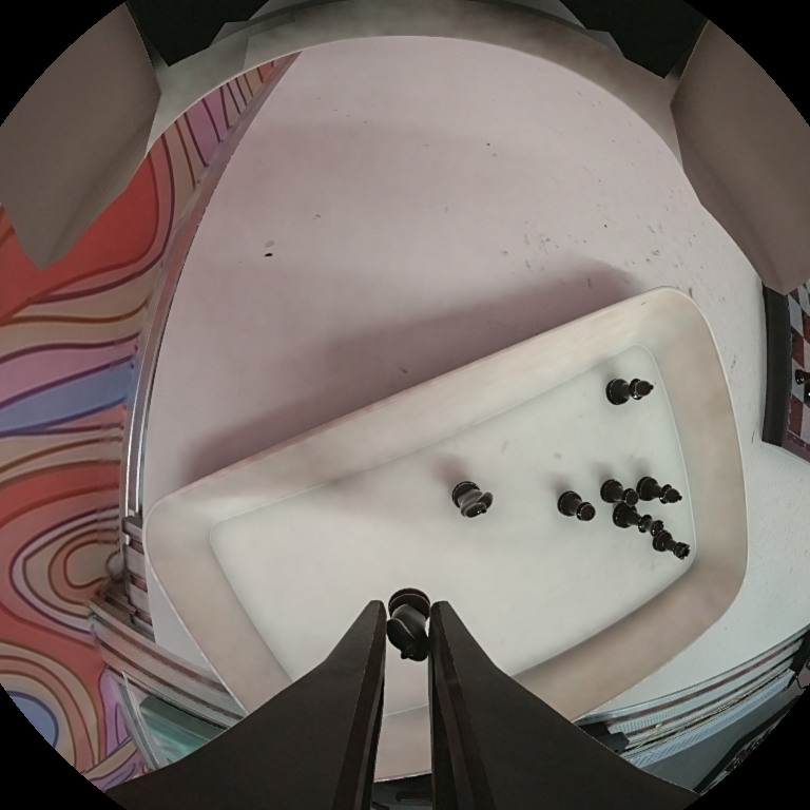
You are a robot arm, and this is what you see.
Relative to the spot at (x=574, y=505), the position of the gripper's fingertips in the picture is lower.
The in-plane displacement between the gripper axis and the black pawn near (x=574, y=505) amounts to 74mm right and 5mm up.
